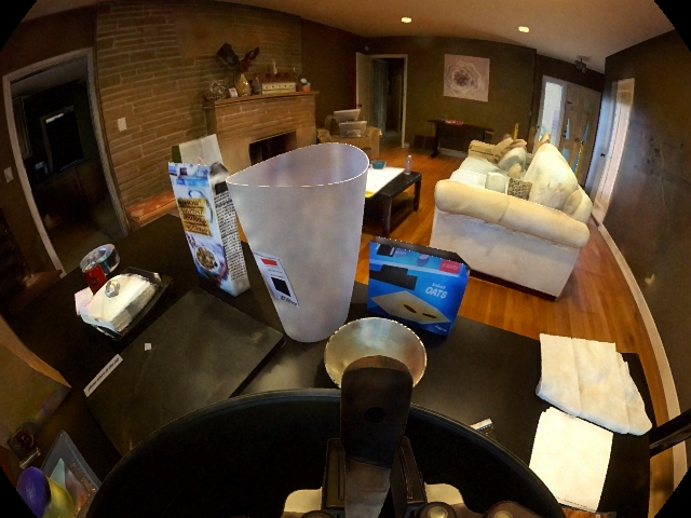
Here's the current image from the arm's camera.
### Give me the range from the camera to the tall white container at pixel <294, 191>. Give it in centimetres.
30.6 cm.

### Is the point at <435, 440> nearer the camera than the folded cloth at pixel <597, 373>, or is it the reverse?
The point at <435, 440>.

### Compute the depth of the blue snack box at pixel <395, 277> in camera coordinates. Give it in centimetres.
51.1 cm.

